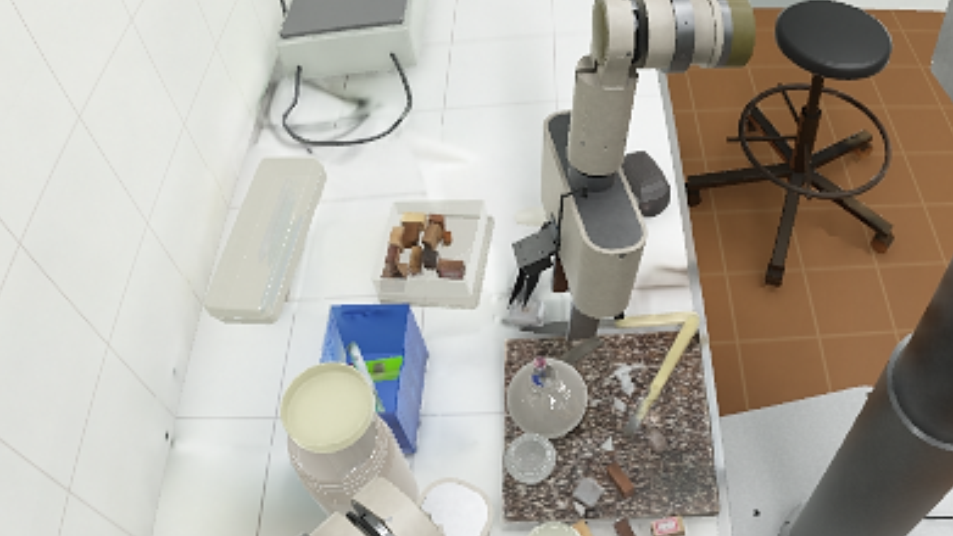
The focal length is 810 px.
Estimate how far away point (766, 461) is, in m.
1.37
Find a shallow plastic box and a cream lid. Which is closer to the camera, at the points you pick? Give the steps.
Shallow plastic box: at (466, 249), depth ~ 95.5 cm
Cream lid: at (340, 412), depth ~ 67.6 cm
Comparison: 67.6 < 95.5
Closer: cream lid
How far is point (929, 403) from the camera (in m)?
0.74
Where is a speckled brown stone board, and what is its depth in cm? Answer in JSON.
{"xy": [659, 483], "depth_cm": 75.4}
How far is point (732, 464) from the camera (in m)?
1.37
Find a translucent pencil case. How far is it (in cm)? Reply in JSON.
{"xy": [257, 257], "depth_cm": 93.1}
